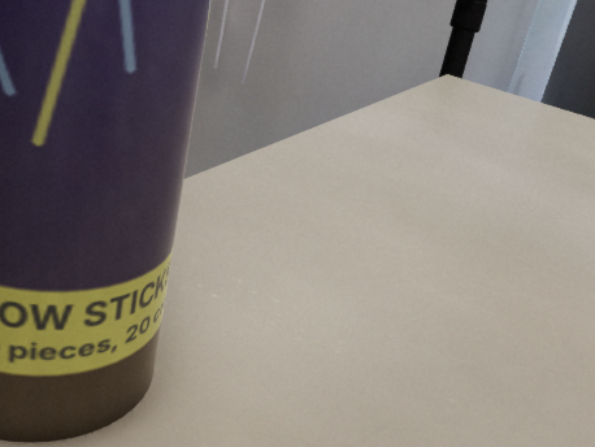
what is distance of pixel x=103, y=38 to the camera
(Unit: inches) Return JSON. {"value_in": 5.0}
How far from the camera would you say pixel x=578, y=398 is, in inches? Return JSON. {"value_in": 9.0}
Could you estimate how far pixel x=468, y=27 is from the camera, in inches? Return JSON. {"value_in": 28.2}
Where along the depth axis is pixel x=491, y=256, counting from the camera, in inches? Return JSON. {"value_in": 12.3}
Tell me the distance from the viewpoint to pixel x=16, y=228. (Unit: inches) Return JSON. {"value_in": 5.5}
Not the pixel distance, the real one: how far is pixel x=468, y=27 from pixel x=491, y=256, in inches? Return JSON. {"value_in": 18.2}
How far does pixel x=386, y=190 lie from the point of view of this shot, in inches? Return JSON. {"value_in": 14.1}
